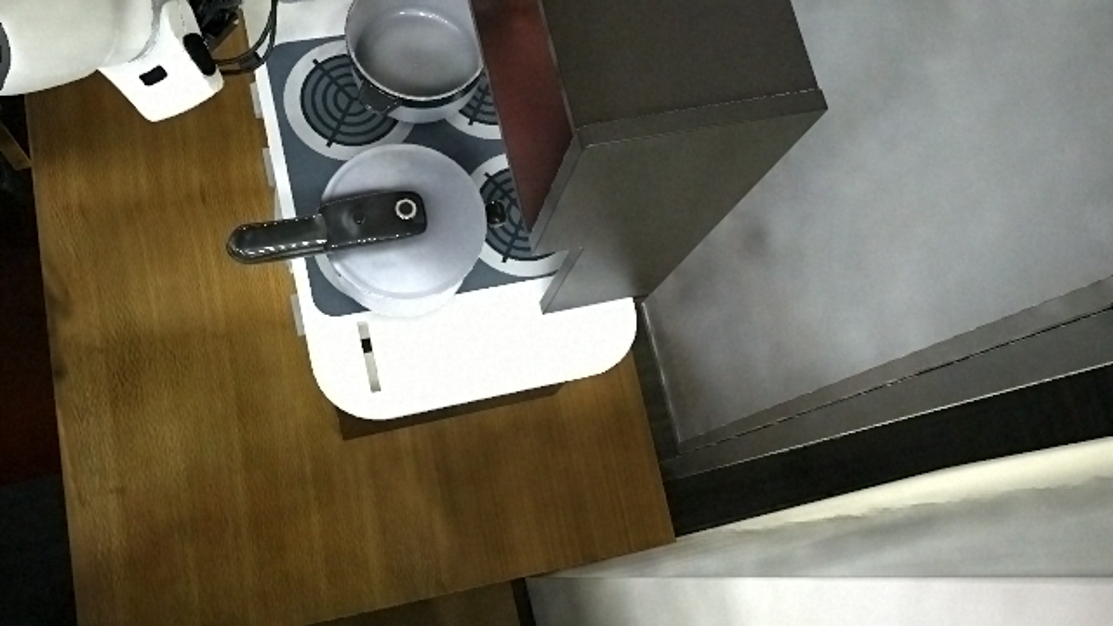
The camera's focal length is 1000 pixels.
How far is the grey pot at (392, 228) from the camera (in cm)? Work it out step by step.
Actual size ≈ 12.7 cm
Opposite edges: (345, 290), (398, 142)
Size in pixels = √((398 − 345)² + (290 − 142)²) = 157 px
Depth = focal length × actual size ÷ size in pixels = 1000 × 12.7 ÷ 157 = 80.9 cm
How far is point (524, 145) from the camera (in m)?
0.686
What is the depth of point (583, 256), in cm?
71.8
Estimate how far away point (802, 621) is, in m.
0.526
